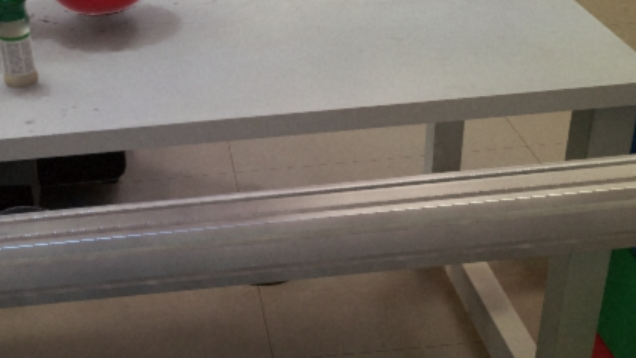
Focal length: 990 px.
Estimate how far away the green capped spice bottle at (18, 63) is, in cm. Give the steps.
Actual size ≈ 6.2 cm
Endpoints: (14, 31), (22, 87)
Apparent size = √((22 - 14)² + (87 - 31)²) = 57 px
Depth = focal length × actual size / apparent size = 990 × 6.2 / 57 = 107.7 cm
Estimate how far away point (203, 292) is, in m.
1.670
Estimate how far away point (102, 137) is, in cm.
99.3
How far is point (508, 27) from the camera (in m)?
1.143
